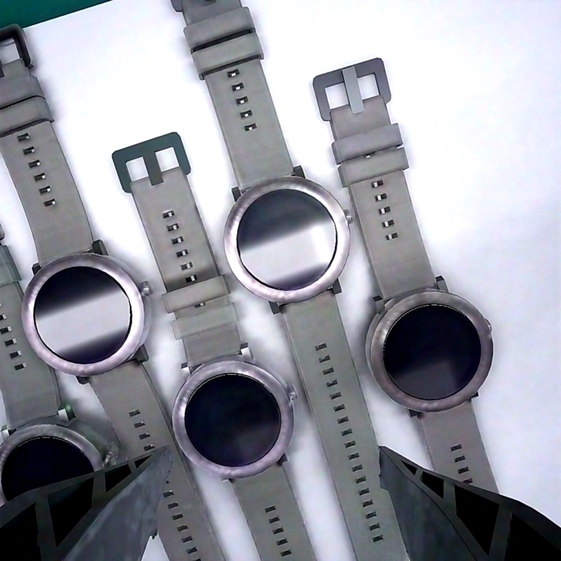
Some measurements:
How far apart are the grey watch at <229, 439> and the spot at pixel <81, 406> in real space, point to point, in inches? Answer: Looks like 2.5 inches.
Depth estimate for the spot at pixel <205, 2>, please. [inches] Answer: 6.3 inches.
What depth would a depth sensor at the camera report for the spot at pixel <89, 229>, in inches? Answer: It's about 6.6 inches away.
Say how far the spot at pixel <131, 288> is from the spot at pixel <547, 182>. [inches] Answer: approx 6.5 inches
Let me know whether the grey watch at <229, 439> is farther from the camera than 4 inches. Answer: Yes.
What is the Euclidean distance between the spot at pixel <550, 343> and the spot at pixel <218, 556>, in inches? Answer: About 6.4 inches apart.
